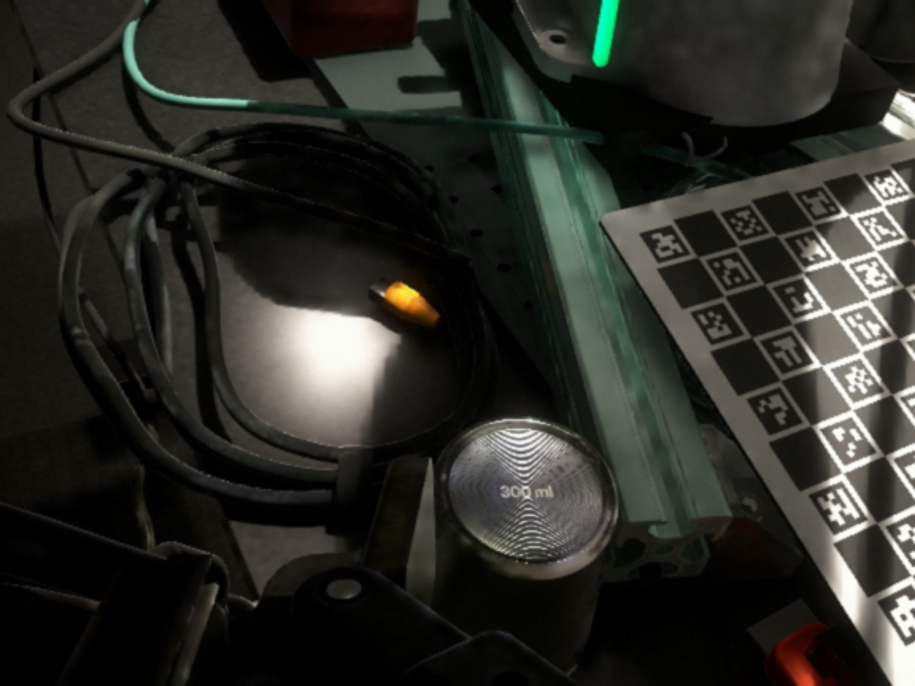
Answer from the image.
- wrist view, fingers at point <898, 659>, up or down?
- down
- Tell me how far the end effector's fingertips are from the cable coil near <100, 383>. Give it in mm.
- 265mm
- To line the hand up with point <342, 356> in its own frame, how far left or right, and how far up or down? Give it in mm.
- 103mm left, then 54mm down
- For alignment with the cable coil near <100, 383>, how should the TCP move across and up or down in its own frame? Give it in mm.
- 184mm left, then 49mm down
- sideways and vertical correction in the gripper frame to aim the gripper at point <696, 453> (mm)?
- 33mm right, then 65mm down
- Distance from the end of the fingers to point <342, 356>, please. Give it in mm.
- 257mm
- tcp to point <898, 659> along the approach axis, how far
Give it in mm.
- 99mm
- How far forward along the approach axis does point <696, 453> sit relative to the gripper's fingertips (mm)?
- 153mm
